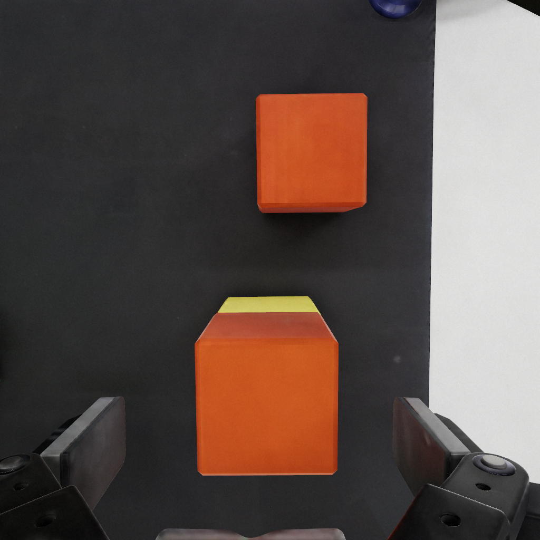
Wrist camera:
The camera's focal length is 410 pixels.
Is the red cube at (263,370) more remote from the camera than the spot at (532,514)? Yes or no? yes
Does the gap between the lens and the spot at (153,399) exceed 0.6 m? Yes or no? no
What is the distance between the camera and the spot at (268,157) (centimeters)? 18.3
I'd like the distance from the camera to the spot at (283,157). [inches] 7.2
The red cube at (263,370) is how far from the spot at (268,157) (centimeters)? 9.5
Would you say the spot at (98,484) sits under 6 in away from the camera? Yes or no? yes
